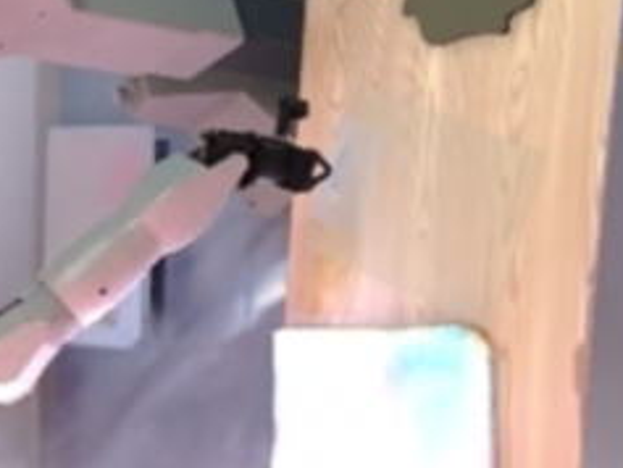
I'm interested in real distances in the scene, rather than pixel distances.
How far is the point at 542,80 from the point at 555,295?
321mm

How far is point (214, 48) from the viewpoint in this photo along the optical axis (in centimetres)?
253.9

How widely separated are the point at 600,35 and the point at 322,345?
68.3 centimetres

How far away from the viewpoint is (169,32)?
2.41 m

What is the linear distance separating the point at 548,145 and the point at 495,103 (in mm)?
116

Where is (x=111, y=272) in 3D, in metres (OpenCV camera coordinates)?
(-0.274, 0.054, 2.025)

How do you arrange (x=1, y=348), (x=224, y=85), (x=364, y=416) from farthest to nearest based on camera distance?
(x=224, y=85) > (x=364, y=416) > (x=1, y=348)

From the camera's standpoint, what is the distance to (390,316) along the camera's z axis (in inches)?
89.91

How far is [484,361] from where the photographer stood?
7.057 ft

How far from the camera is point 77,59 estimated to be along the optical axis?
2406 millimetres

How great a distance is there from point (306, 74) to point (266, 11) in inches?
11.33

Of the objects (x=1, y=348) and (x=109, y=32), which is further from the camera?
(x=109, y=32)

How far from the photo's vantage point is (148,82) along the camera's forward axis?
2.77m

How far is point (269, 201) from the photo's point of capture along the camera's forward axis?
2961 mm

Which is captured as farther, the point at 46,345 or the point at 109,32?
the point at 109,32

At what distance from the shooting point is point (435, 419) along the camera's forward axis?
7.245ft

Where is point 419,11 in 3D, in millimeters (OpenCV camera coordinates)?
(170, -347, 2267)
